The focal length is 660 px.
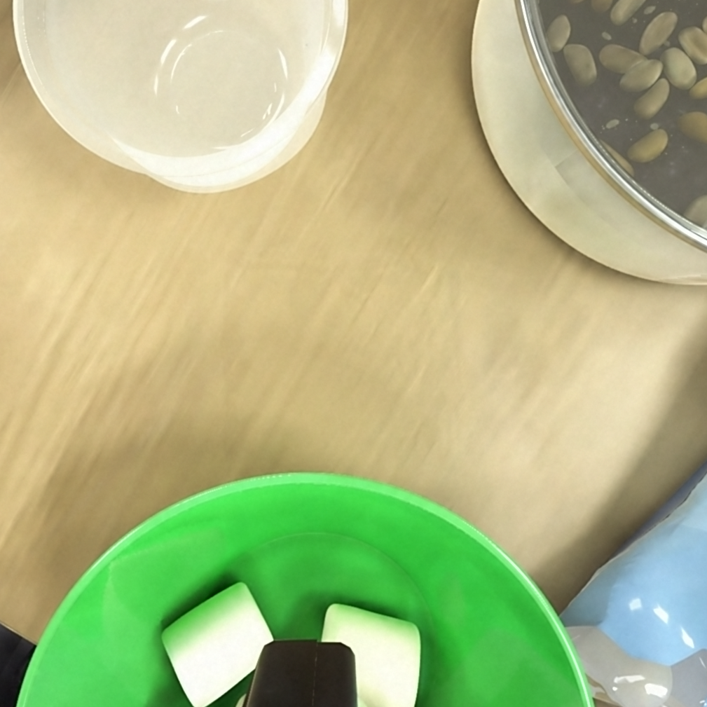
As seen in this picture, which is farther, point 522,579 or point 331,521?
point 331,521

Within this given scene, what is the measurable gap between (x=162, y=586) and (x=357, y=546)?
0.225 feet

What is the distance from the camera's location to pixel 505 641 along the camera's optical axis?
0.21 metres

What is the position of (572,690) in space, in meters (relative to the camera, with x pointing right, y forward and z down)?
(0.059, 0.184, 0.091)

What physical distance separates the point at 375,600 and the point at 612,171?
0.547 feet

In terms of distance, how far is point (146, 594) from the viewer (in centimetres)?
21.3

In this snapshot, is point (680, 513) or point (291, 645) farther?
point (680, 513)

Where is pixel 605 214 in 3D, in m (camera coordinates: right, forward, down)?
(0.072, 0.189, -0.040)

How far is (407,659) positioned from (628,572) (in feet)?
0.26

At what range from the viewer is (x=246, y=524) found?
22.3 cm

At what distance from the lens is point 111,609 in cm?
20.0

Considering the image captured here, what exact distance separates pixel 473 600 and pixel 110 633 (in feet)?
0.38

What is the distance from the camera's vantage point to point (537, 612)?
18.4cm

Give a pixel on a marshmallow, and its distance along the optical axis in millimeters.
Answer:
(219, 651), 213 millimeters

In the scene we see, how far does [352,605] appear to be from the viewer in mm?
243

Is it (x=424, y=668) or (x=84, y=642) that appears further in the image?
(x=424, y=668)

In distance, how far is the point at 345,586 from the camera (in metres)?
0.24

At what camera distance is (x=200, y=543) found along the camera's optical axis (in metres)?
0.22
